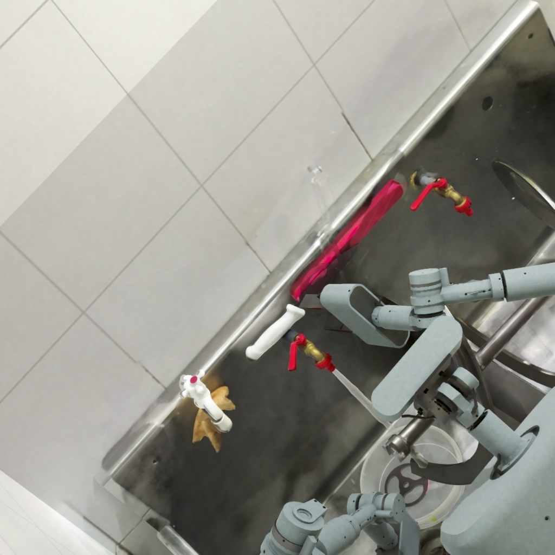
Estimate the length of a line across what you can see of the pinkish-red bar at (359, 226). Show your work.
Physical size ≈ 31.0 cm
Opposite edges: (294, 298), (399, 183)
Size in the image = sqrt((399 - 294)^2 + (298 - 183)^2) = 156 px
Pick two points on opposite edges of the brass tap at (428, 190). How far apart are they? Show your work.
Physical size ≈ 9.0 cm
Opposite edges: (410, 207), (444, 178)
Size in the image = sqrt((444 - 410)^2 + (207 - 178)^2) = 45 px
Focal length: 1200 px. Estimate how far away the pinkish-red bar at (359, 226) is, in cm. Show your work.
Distance = focal length * physical size / size in the image = 1200 * 31.0 / 156 = 238.5 cm
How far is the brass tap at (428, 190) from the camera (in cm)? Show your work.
Distance = focal length * physical size / size in the image = 1200 * 9.0 / 45 = 240.0 cm
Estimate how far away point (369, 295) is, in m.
2.10
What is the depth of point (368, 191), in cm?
233.8
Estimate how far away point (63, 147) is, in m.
1.93
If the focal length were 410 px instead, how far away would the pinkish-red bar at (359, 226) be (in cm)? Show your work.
Distance = focal length * physical size / size in the image = 410 * 31.0 / 156 = 81.5 cm
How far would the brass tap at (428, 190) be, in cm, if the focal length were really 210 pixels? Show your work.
Distance = focal length * physical size / size in the image = 210 * 9.0 / 45 = 42.0 cm
